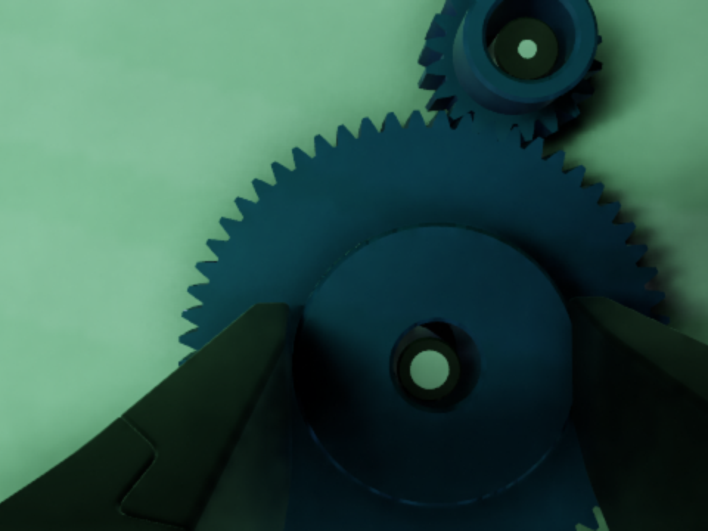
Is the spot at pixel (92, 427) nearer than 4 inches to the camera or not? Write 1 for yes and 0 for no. 0
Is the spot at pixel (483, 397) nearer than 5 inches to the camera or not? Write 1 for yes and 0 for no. 1
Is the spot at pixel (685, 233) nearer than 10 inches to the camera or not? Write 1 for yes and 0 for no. 1
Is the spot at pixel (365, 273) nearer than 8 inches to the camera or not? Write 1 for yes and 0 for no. 1
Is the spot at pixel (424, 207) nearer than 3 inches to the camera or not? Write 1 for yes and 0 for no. 0
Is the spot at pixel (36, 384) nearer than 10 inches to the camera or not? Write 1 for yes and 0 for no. 1
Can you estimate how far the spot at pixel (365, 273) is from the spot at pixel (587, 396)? 1.1 inches.
